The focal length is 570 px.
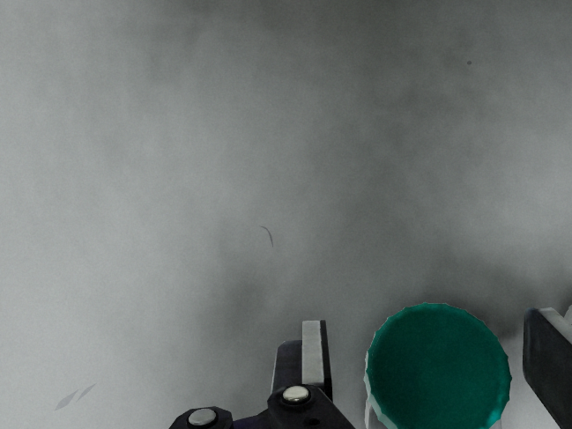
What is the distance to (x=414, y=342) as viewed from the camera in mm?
164

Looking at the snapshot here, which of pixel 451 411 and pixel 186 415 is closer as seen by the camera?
pixel 186 415

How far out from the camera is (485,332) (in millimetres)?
164

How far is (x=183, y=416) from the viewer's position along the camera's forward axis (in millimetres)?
112

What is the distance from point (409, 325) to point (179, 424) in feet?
0.27

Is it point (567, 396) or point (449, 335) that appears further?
point (449, 335)

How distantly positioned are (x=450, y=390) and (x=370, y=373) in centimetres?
2.2

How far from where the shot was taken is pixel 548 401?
0.464 ft

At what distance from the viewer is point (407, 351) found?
6.40 inches

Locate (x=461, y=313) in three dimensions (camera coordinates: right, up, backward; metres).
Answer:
(0.052, -0.029, -0.167)

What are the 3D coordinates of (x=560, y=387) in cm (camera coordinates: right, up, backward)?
(6.5, -4.1, -13.4)

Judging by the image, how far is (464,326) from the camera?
165mm

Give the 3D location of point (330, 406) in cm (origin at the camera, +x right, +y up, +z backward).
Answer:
(0.9, -3.7, -11.0)

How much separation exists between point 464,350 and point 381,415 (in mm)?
30

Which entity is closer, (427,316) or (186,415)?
(186,415)

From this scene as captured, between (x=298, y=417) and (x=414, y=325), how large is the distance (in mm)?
69

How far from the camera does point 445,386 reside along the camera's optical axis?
0.514ft

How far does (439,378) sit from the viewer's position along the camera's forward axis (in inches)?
6.22

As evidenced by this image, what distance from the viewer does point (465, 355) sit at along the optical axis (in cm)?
16.1

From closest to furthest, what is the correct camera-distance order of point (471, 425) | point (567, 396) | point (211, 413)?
point (211, 413) < point (567, 396) < point (471, 425)

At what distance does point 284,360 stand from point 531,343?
67 mm

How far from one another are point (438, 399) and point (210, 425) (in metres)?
0.07

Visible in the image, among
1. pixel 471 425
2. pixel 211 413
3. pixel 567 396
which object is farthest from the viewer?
pixel 471 425
